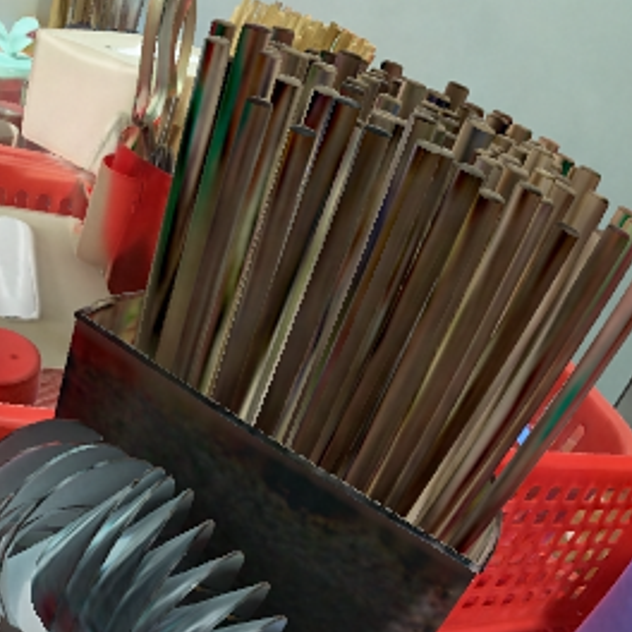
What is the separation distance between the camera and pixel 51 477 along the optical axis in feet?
0.547

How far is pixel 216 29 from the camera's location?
169mm

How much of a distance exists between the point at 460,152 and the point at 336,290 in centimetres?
4.4

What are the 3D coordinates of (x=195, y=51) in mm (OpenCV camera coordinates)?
(-99, -227, 639)

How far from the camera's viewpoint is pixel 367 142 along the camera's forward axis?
151mm

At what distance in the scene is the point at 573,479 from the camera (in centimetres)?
39.4

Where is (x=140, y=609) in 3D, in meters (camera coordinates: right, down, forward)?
(-0.034, 0.058, 0.144)

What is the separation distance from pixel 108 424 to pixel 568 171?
0.131m

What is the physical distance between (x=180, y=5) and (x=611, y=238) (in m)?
0.344

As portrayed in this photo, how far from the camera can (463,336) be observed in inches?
6.35

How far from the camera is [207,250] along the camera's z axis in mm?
170

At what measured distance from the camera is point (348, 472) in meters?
0.181

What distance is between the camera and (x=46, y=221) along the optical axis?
1.513 ft

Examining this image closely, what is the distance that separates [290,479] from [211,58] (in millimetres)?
95

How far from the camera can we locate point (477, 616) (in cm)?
42.0

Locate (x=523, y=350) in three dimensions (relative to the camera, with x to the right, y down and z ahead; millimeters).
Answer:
(48, 8, 177)

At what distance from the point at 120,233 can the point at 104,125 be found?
11.0cm
